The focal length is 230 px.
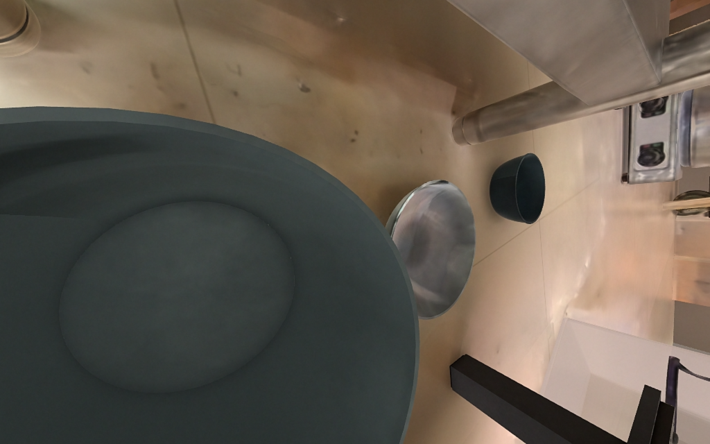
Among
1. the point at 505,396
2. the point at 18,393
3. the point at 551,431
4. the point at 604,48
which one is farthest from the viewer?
the point at 505,396

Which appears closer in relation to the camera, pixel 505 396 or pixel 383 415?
pixel 383 415

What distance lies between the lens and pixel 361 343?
0.142 metres

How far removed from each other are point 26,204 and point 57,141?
0.056m

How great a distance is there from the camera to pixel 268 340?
0.687 feet

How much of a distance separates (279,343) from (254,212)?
119mm

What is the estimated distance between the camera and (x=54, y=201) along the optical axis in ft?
0.303

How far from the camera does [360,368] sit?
0.453ft

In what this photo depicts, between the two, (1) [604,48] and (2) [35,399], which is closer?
(2) [35,399]

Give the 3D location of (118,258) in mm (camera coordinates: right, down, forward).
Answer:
(-160, 25, 154)

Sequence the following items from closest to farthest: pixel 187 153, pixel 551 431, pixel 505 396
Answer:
pixel 187 153
pixel 551 431
pixel 505 396

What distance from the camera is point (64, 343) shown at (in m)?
0.143

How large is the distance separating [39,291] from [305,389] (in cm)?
16.5

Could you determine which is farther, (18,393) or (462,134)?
(462,134)

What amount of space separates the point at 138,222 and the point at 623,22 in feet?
1.031

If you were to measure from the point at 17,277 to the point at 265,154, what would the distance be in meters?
0.149

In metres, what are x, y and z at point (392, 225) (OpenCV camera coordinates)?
(0.039, 0.004, 0.237)

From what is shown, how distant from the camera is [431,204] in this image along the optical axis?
31.5 cm

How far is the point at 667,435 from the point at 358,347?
1.135 ft

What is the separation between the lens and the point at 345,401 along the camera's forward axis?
13.5 centimetres

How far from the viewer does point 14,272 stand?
0.108 m

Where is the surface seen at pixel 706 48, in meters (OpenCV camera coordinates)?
(0.258, -0.127, 0.167)

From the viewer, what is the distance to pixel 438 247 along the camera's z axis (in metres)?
0.335
